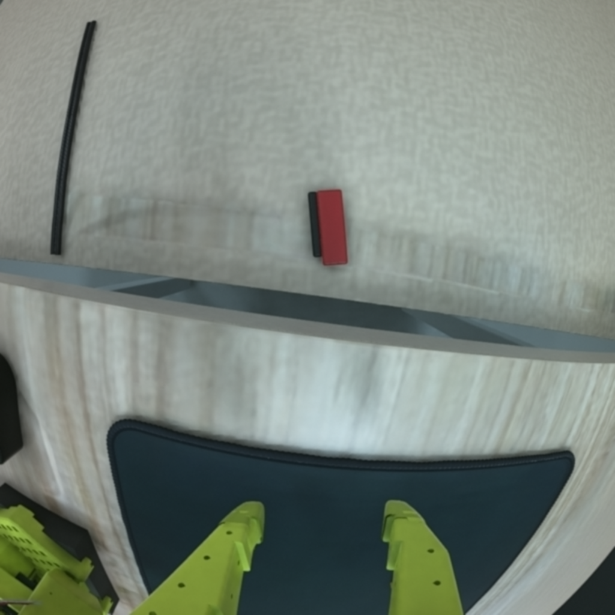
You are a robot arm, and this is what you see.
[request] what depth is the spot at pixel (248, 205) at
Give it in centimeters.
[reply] It's about 13.7 cm away.
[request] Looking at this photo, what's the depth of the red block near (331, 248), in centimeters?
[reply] About 13.4 cm from the camera.
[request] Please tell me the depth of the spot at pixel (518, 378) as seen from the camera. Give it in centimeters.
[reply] It's roughly 10.5 cm from the lens.
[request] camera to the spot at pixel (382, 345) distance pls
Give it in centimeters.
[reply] Maybe 10.2 cm.
